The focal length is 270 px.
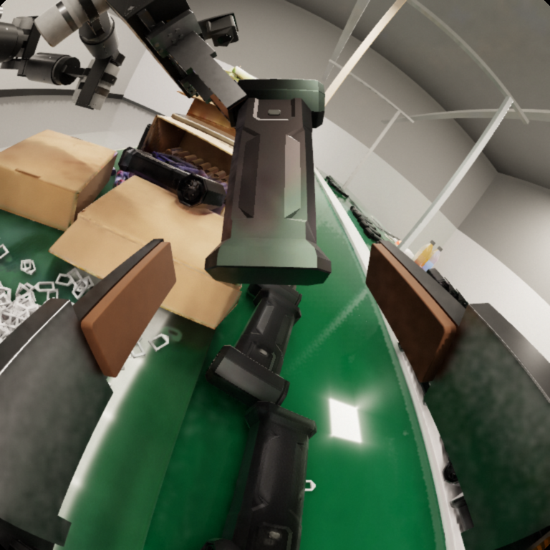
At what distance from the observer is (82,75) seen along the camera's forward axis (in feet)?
1.199

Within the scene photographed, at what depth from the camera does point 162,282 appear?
76 mm

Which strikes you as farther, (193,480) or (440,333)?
(193,480)

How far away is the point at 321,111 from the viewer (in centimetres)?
15.9

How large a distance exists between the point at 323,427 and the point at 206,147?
481 mm

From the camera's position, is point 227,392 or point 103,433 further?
point 227,392

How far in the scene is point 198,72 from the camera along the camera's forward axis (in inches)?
5.60

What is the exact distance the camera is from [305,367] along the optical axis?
0.311 metres

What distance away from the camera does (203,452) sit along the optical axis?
0.549 feet

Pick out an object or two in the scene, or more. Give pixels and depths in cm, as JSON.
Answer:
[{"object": "flat tablet panel", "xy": [205, 129], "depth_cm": 34.7}]

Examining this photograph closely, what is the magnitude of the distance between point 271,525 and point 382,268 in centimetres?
17.1

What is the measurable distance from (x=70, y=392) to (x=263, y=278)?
0.111m

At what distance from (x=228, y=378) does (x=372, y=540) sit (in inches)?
8.71

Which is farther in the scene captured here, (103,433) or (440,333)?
(103,433)

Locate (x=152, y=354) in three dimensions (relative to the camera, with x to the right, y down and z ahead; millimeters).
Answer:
(-100, 64, 193)

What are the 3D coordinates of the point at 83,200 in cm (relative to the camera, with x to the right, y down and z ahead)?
(-21.1, -8.2, 23.1)

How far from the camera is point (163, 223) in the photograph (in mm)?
250

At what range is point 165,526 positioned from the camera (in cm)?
10.6
